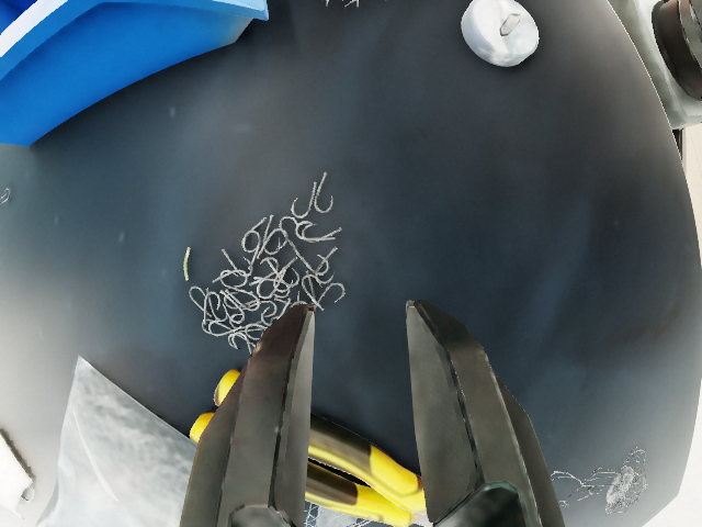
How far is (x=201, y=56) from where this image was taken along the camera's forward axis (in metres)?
0.125

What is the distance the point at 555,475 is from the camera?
17.1 cm

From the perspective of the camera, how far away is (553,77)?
12.7 cm

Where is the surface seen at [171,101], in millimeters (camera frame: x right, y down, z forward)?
(-86, -77, 129)

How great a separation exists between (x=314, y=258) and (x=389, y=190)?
0.143 feet

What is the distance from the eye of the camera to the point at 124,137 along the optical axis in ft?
0.430

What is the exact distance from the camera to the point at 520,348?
0.151 meters

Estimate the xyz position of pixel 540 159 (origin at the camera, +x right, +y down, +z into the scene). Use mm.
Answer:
(91, -50, 135)

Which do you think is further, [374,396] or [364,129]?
[374,396]

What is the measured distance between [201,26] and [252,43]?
2.8 cm

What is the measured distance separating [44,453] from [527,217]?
41.3 cm

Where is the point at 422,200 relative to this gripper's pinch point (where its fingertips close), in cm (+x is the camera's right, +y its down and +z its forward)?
(2.7, -3.9, 5.3)

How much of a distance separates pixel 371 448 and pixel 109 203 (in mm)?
184

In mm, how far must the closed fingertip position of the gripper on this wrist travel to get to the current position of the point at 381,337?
68

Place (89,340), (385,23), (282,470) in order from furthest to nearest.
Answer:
(89,340)
(385,23)
(282,470)

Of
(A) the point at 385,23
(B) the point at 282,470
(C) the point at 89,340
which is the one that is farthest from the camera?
(C) the point at 89,340

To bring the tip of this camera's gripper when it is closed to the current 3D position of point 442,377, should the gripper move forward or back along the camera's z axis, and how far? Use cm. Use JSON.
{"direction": "back", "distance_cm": 3.4}

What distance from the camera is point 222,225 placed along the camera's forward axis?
14.0 centimetres

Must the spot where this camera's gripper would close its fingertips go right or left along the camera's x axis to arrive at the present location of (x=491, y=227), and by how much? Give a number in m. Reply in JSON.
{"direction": "right", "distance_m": 0.061}

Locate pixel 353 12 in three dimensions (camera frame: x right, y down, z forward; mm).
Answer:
(1, -116, 123)

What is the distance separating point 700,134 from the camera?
0.819m

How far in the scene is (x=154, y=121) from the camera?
0.130 metres

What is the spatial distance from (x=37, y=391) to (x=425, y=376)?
28.2 cm

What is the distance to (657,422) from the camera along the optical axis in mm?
168

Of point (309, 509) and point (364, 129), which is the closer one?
point (364, 129)

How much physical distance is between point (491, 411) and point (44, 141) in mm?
243

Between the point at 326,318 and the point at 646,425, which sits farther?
the point at 646,425
